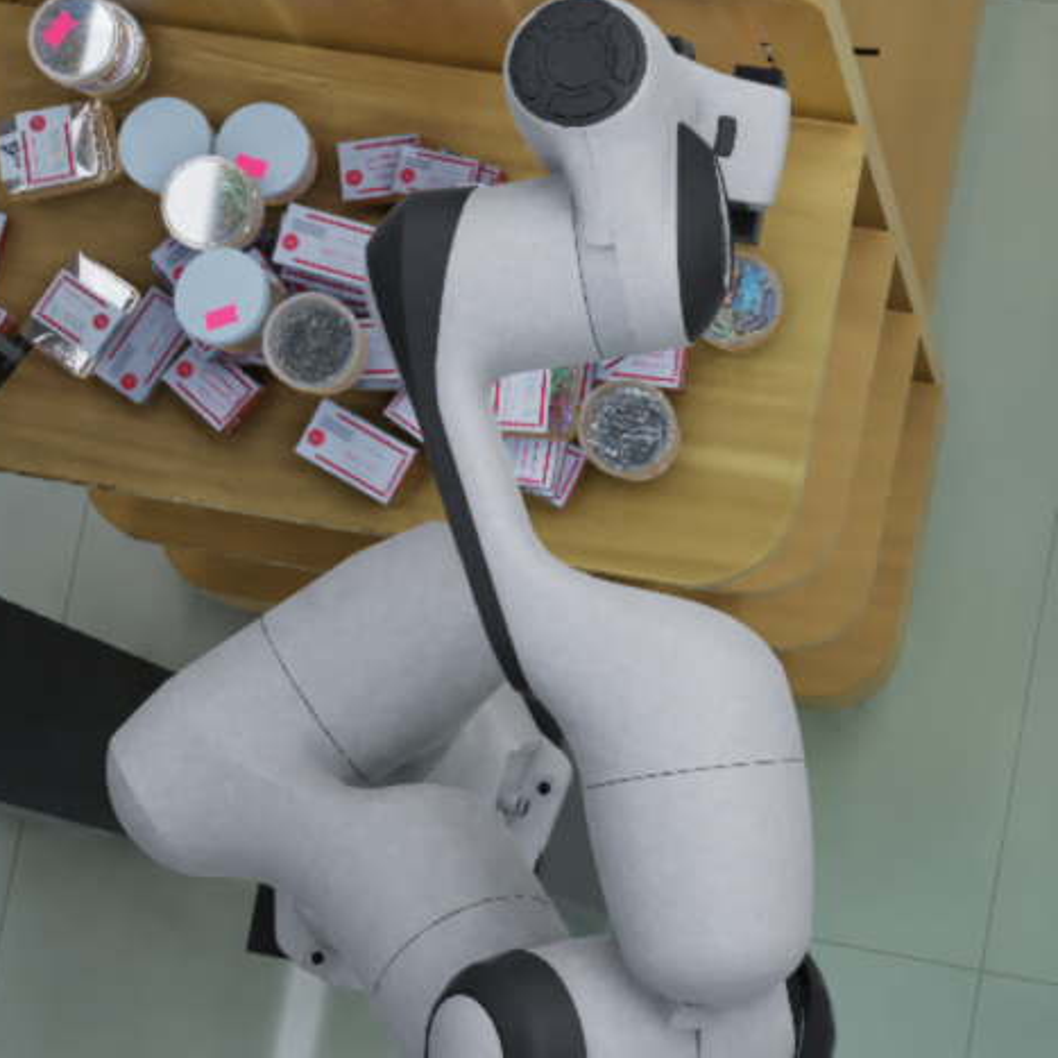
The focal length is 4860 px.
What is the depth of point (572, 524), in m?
3.032
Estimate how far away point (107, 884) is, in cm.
400.6
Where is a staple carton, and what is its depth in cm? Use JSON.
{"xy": [352, 433], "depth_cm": 303.6}
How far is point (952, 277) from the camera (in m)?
3.978
